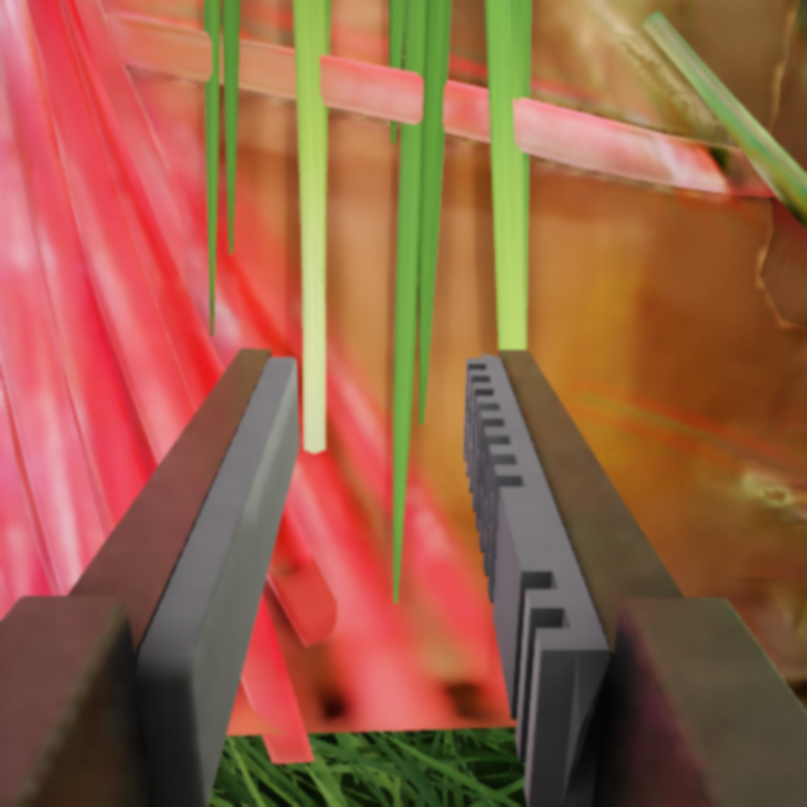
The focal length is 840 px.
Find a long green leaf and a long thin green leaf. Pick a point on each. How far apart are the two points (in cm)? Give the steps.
Long green leaf: at (509, 78), depth ≈ 21.0 cm
Long thin green leaf: at (211, 10), depth ≈ 20.8 cm
Offset in the image plane ≈ 7.5 cm
Depth offset = 21.0 − 20.8 = 0.2 cm
Straight-line distance = √(offset in the image plane² + depth offset²) = √(7.5² + 0.2²) = 7.5 cm
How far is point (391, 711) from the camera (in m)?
0.23
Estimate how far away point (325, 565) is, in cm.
22.2
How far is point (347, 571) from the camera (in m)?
0.22
